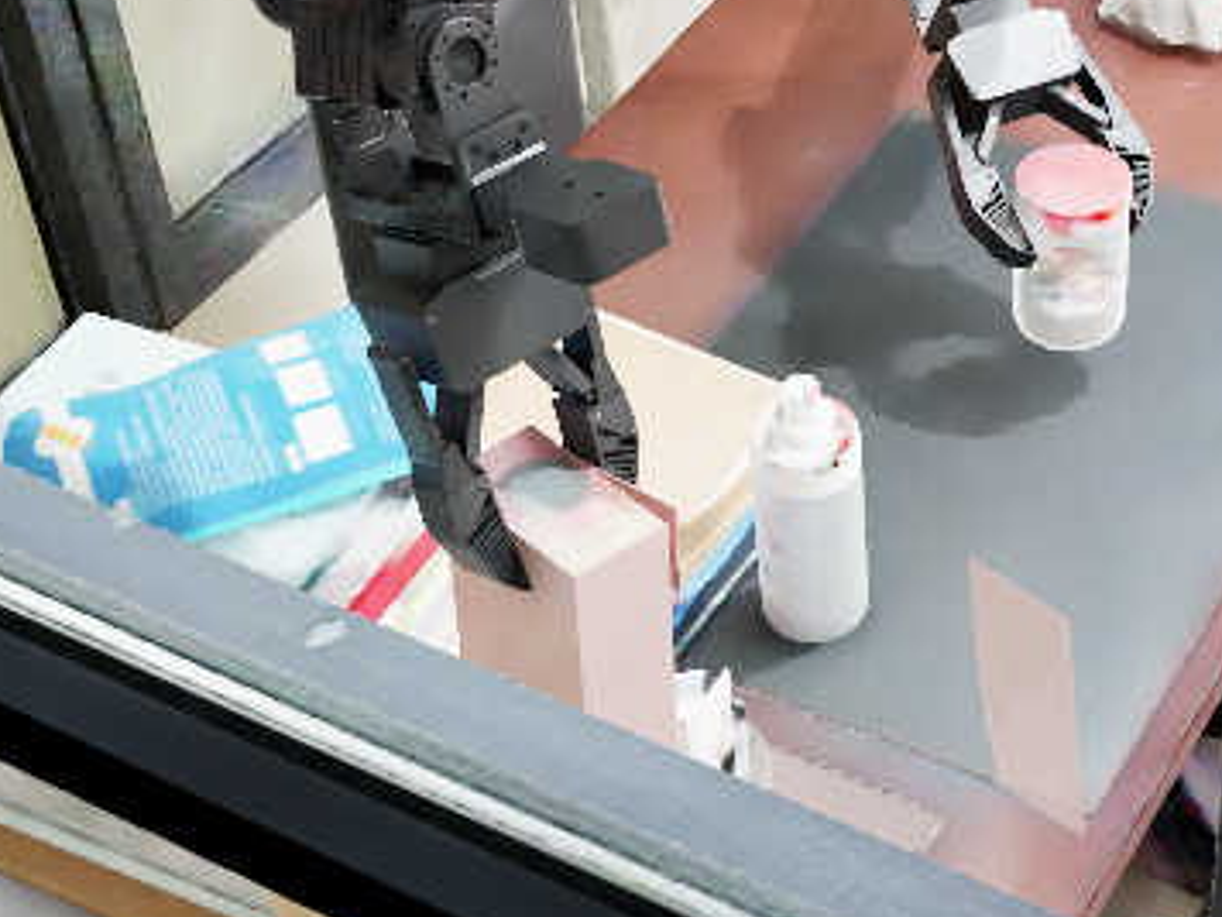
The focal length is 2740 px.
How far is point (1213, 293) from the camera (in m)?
1.789
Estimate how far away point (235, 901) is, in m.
1.367
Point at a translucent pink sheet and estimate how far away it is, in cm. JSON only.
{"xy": [1017, 729], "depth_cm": 143.7}
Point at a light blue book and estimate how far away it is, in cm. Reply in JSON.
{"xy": [60, 376], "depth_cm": 136.6}
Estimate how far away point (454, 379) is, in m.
1.135
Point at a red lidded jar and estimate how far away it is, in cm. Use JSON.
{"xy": [1069, 276], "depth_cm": 163.9}
